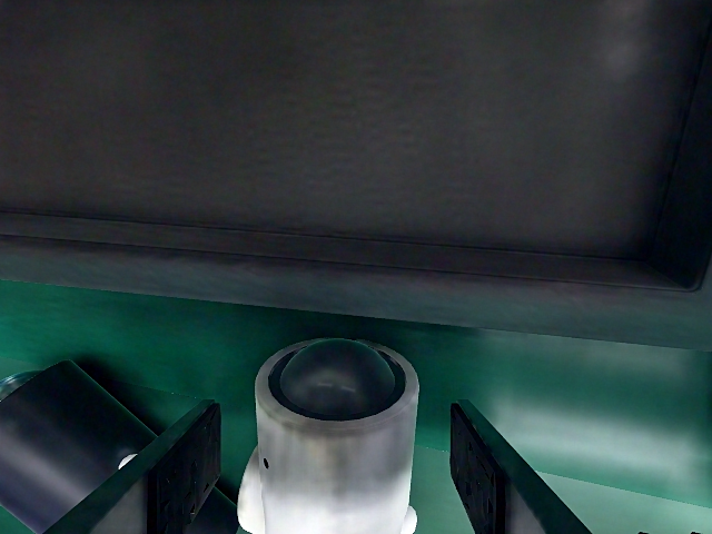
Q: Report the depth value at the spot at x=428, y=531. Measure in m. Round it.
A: ~0.19 meters
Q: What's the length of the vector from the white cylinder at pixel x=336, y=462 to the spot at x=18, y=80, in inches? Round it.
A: ~6 inches
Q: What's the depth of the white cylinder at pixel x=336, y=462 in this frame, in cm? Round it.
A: ~12 centimeters
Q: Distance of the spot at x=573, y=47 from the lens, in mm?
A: ~113 millimeters
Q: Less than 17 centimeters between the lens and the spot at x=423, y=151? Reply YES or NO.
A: YES
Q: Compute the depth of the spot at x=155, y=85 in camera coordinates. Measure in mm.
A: ~134 millimeters
